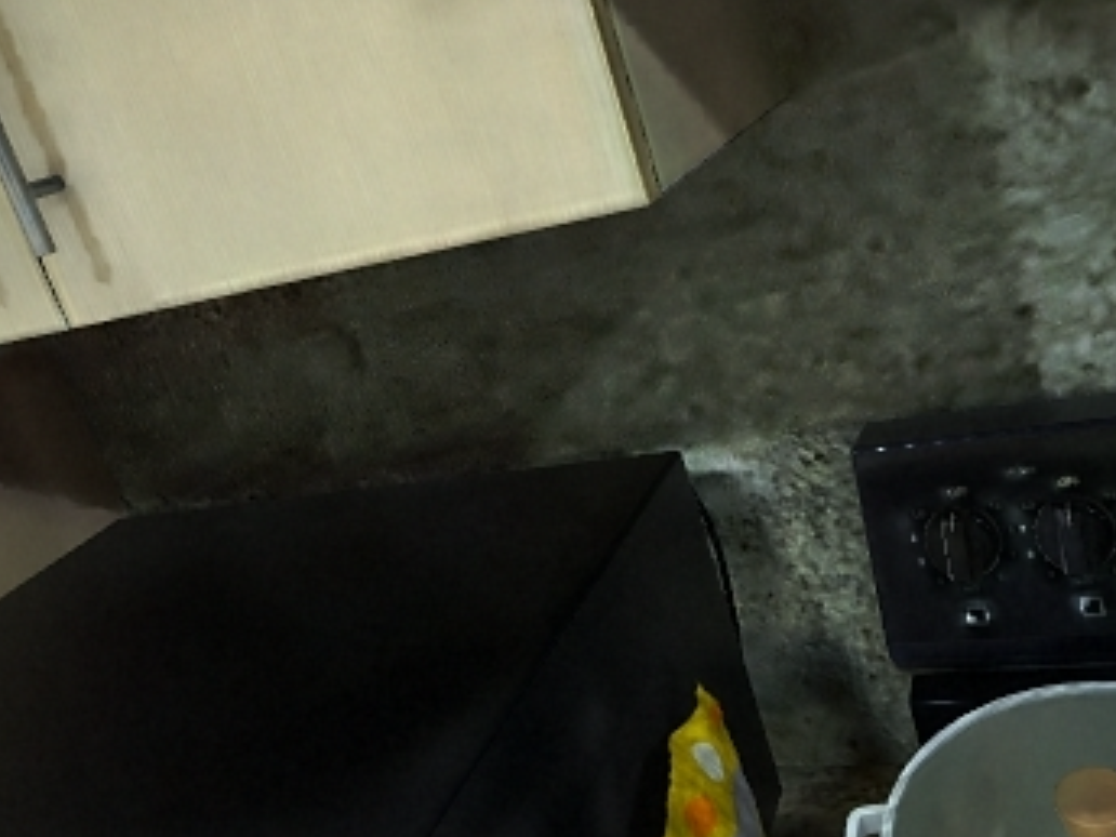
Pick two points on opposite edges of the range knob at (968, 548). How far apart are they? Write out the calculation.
Real size ≈ 5.1 cm
Edge pixels: (934, 514), (990, 570)
Size in pixels = sqrt((990 - 934)^2 + (570 - 514)^2) = 79 px
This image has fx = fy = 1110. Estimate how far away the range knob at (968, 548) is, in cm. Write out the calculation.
Depth = focal length * real size / size in pixels = 1110 * 5.1 / 79 = 71.7 cm
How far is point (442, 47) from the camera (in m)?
0.542
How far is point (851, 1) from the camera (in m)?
0.767
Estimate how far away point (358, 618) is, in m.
0.743
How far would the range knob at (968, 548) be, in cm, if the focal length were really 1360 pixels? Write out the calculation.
Depth = focal length * real size / size in pixels = 1360 * 5.1 / 79 = 87.8 cm
